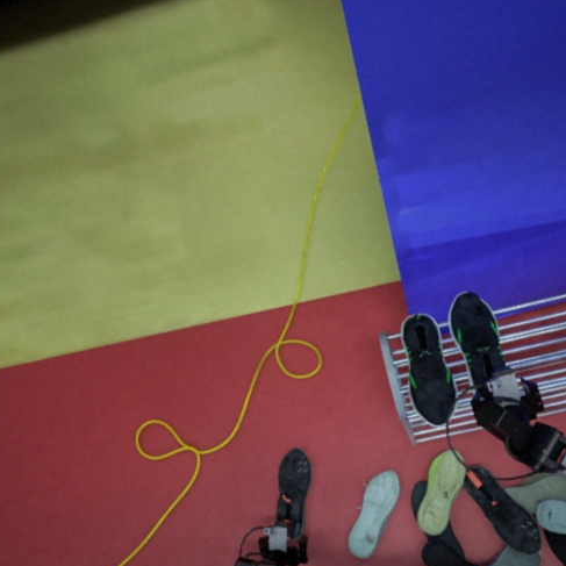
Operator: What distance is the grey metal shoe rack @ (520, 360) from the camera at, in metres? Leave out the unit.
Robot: 1.88
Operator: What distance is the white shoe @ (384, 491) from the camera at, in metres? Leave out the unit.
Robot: 2.01
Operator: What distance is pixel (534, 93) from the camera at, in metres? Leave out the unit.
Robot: 1.02
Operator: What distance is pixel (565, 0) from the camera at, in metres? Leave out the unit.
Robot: 0.85
